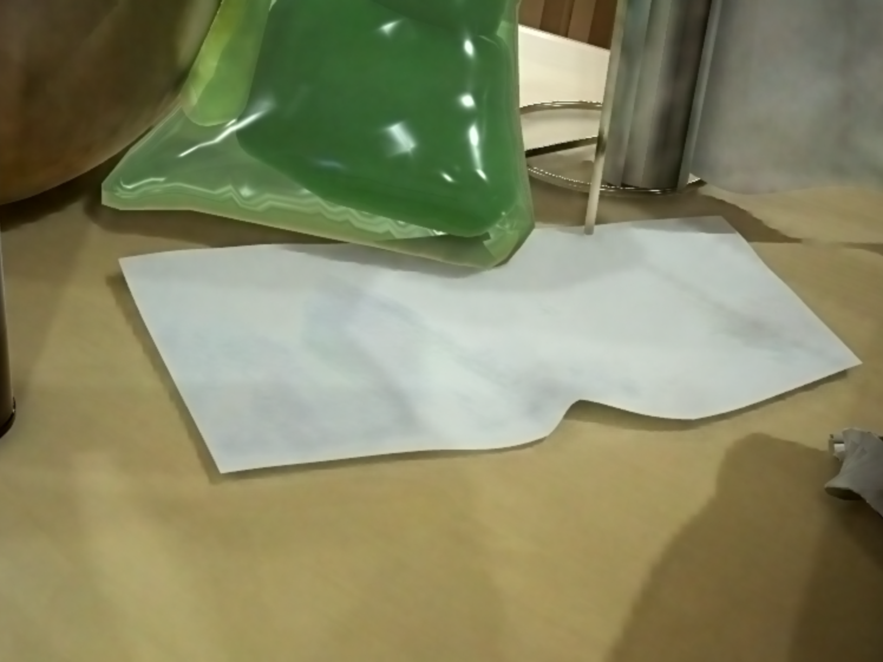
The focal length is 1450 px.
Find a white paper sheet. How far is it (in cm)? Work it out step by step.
Pixel: (697, 288)
Edge pixels: (165, 364), (808, 306)
Apparent size = √((808 − 165)² + (364 − 306)²) = 646 px
Real size ≈ 27.1 cm
Depth = focal length × real size ÷ apparent size = 1450 × 27.1 ÷ 646 = 60.8 cm
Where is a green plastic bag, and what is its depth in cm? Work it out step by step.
Pixel: (324, 150)
Edge pixels: (145, 134), (522, 134)
Apparent size = 522 − 145 = 377 px
Real size ≈ 17.0 cm
Depth = focal length × real size ÷ apparent size = 1450 × 17.0 ÷ 377 = 65.4 cm
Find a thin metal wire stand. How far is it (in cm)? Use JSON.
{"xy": [538, 151], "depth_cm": 73.5}
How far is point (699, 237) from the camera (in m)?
0.665
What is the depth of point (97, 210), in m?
0.672
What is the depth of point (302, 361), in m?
0.550
